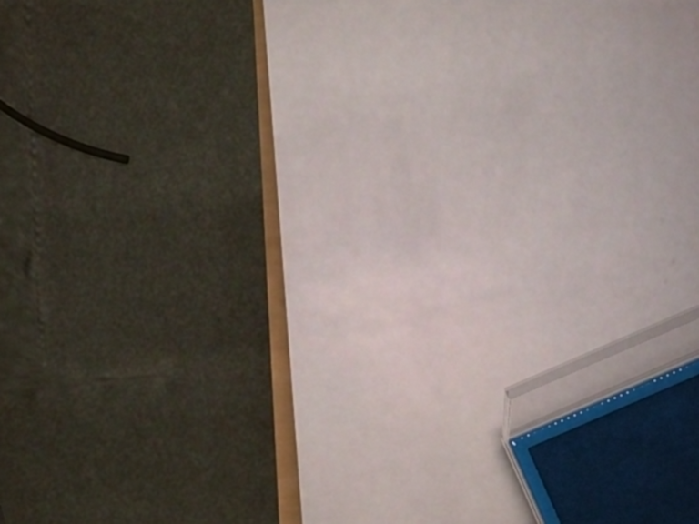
What's the depth to the spot at pixel [322, 400]? Measure in inches. Answer in JSON. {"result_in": 14.4}
For this image, determine the depth of the spot at pixel [504, 213]. Measure in inches. Answer in JSON. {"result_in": 14.9}
Find the distance between the spot at pixel [375, 149] and the camera. Measure in inches. Answer in JSON. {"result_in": 14.9}
distance from camera to the spot at pixel [460, 382]? Measure in inches. Answer in JSON. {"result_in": 14.5}
the depth at the spot at pixel [441, 19]? Measure in inches. Answer in JSON. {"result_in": 15.2}
Give the depth of the spot at pixel [461, 81] relative to the camera. Measure in inches. Answer in JSON. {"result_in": 15.1}
Camera-to-spot at pixel [387, 339] range? Measure in inches. Answer in JSON. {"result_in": 14.6}
So how far is the spot at pixel [460, 382] from the spot at pixel [375, 149]? Measure in inches. Answer in JSON. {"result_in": 5.1}
